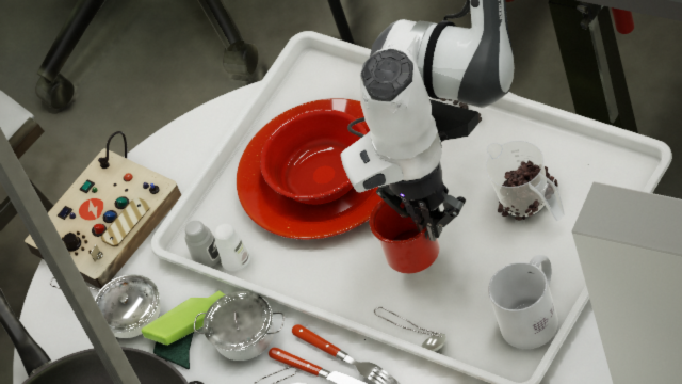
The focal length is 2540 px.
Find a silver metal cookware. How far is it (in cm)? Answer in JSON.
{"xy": [222, 324], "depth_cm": 359.0}
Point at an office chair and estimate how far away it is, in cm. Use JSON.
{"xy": [57, 98], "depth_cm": 492.6}
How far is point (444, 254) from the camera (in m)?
3.617
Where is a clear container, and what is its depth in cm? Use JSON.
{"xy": [510, 149], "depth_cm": 361.3}
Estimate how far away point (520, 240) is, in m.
3.601
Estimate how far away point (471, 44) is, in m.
3.282
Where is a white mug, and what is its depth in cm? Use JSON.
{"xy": [519, 310], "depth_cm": 341.3}
